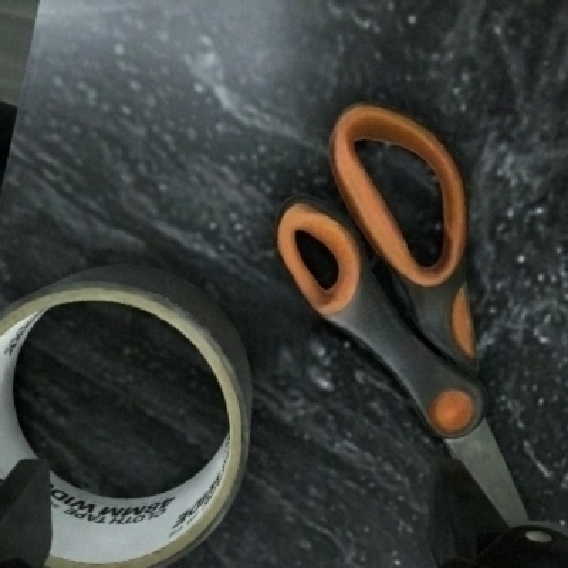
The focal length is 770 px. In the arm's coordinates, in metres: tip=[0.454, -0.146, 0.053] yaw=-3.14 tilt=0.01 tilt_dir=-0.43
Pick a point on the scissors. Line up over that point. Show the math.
Scissors: at (467, 438)
Going straight down, the gripper lands at: (243, 438)
Gap right in the picture ≈ 0.074 m
Gap up in the picture ≈ -0.013 m
Picture right, in the arm's axes = (cos(yaw), sin(yaw)) = (cos(-3.14), sin(-3.14)) = (-1.000, -0.002)
Picture up, in the arm's axes = (-sin(yaw), cos(yaw)) = (0.002, -1.000)
Move = gap right × picture right + gap up × picture up = 0.074 × (-1.000, -0.002) + (-0.013) × (0.002, -1.000) = (-0.074, 0.013) m
Goal = tip + move = (0.454, -0.146) + (-0.074, 0.013) = (0.380, -0.133) m
Distance to move = √((-0.074)² + 0.013²) = 0.075 m
Lined up before the move (within 0.02 m)? 0.075 ≥ 0.02, so no
